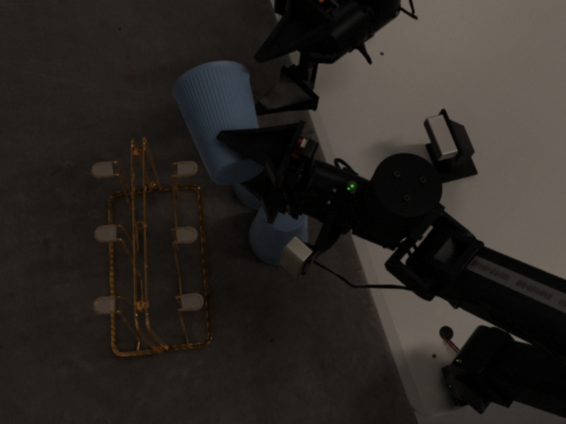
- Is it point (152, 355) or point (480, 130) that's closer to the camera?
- Point (152, 355)
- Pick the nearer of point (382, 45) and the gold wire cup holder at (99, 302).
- The gold wire cup holder at (99, 302)
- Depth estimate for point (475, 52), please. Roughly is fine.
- 40 in
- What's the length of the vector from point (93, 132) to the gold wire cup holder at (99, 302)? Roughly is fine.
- 13 in
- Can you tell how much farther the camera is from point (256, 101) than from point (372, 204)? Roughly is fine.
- 16 in
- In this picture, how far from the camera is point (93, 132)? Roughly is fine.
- 36 in
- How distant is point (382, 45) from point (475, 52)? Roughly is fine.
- 6 in
